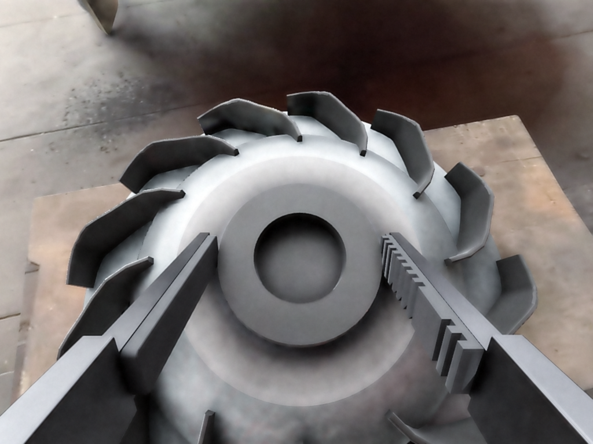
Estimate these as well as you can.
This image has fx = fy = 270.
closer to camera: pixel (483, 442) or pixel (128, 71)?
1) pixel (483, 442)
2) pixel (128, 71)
1

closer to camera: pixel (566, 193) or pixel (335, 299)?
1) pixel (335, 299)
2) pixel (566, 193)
1

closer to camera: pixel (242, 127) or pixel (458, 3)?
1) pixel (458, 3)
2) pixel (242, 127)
2

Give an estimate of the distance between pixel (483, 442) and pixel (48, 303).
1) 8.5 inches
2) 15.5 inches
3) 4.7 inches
1

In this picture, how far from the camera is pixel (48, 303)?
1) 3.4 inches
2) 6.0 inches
2

